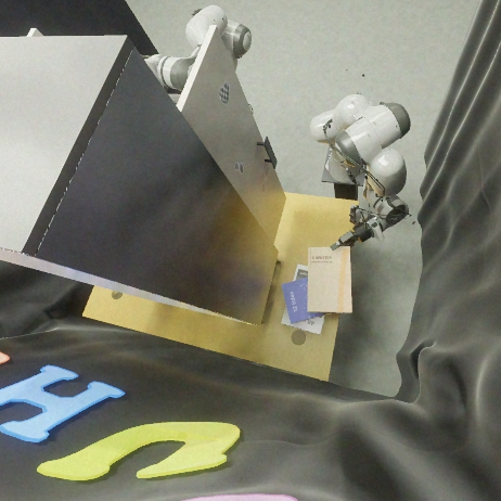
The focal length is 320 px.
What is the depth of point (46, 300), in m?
1.628
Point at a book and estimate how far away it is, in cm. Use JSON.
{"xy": [300, 307], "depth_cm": 128.7}
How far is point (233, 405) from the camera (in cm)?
105.8
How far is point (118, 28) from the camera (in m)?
1.850
